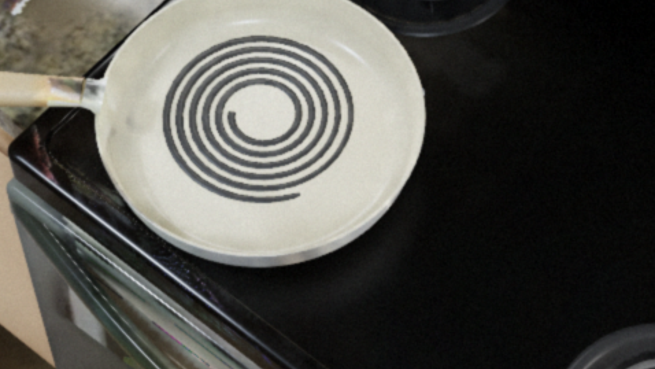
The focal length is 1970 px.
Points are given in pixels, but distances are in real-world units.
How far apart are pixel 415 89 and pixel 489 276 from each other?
0.177m

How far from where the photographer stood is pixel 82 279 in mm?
1764

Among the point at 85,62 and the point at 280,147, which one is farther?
the point at 85,62

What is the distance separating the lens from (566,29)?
1.824m

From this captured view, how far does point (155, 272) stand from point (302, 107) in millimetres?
203

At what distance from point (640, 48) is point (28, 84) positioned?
56.0 centimetres

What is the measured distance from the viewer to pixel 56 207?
5.771ft

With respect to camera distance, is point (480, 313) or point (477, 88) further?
point (477, 88)

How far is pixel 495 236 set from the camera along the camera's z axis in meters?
1.715

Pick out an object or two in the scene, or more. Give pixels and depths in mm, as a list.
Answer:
- cream pan (351, 192): 1721 mm

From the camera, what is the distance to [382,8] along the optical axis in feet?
6.104

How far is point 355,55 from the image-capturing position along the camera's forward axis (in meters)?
1.789

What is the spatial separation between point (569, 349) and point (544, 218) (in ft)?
0.415

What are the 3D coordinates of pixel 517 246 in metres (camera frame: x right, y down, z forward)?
(0.165, 0.054, 1.710)

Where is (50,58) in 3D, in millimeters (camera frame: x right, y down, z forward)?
(-265, -121, 1877)

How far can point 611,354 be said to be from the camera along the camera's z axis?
65.42 inches

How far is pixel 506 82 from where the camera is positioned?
70.65 inches
